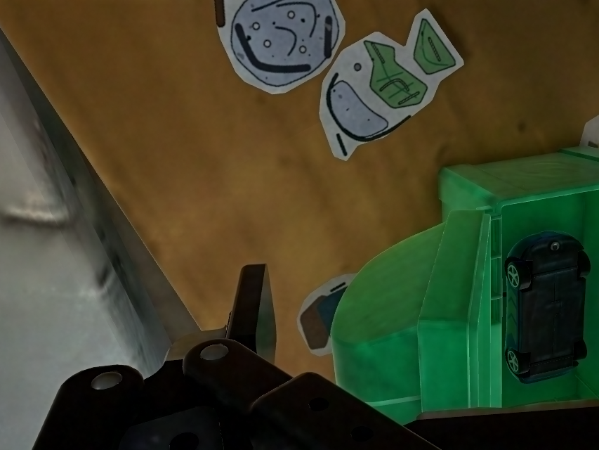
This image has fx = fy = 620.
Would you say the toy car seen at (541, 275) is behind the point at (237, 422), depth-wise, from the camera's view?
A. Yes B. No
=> A. Yes
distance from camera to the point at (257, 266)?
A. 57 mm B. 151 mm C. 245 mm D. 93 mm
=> B. 151 mm
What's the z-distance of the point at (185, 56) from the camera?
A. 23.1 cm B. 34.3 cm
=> A. 23.1 cm
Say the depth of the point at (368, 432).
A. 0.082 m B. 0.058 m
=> A. 0.082 m
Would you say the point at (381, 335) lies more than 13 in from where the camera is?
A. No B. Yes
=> A. No
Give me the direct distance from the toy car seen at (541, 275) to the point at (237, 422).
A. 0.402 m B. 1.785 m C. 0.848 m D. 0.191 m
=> D. 0.191 m
